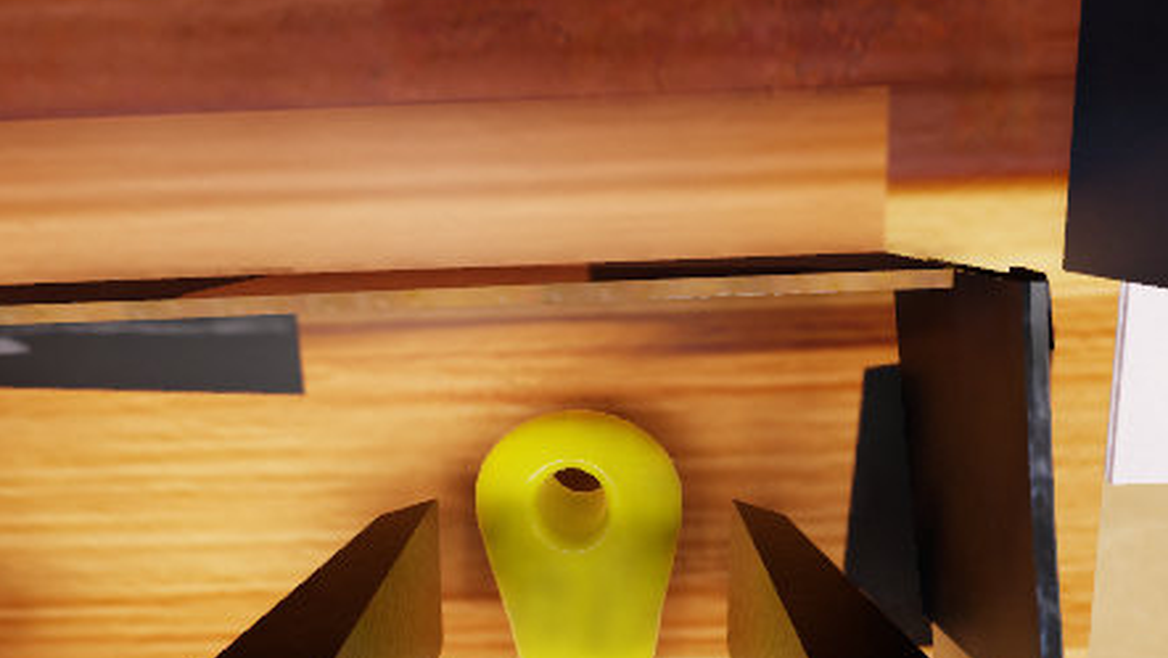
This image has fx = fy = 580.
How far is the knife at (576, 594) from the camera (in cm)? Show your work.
Real size ≈ 2.6 cm
Edge pixels: (499, 594), (665, 594)
Size in the image = 665 − 499 = 166 px
Depth = focal length × real size ÷ size in the image = 580 × 2.6 ÷ 166 = 9.1 cm
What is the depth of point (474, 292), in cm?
7.5
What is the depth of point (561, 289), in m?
0.075
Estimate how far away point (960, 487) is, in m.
0.085
